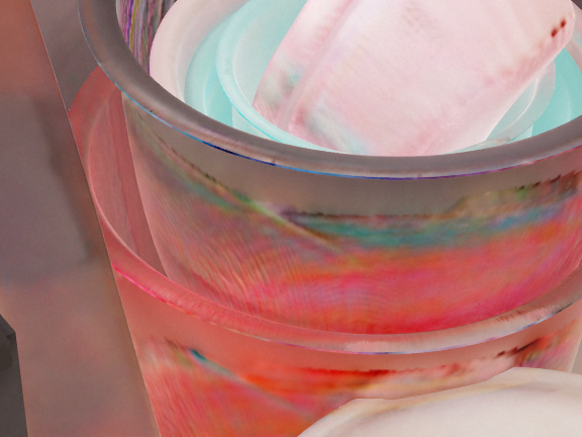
depth to the point at (x=486, y=18) (cm): 105.1
the point at (x=279, y=163) depth estimate (cm): 98.7
the point at (x=386, y=188) depth from viewpoint (cm): 101.4
the point at (x=256, y=31) compared to the point at (x=524, y=28), nearer: point at (x=524, y=28)
distance camera to the point at (x=127, y=306) (cm): 120.4
depth reading for the point at (x=423, y=364) (cm): 112.5
real distance the point at (x=127, y=306) to the point at (x=524, y=28) (cm): 34.3
